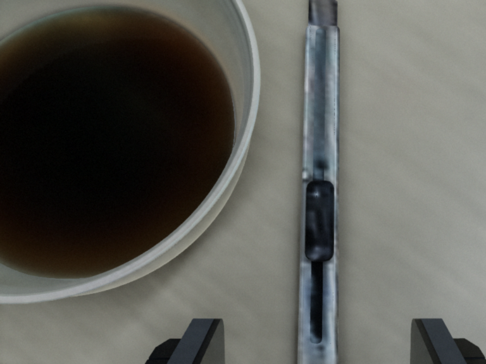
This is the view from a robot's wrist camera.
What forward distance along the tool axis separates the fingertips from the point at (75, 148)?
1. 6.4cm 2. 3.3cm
1. 6.4cm

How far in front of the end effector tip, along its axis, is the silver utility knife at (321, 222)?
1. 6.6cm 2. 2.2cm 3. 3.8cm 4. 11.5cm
1. 6.6cm

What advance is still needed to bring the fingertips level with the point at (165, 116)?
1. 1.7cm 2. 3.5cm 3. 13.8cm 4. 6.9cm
4. 6.9cm

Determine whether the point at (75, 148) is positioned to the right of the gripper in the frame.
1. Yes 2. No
2. No

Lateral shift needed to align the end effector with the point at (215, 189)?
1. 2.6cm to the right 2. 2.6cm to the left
2. 2.6cm to the left

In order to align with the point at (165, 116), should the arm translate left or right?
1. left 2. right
1. left

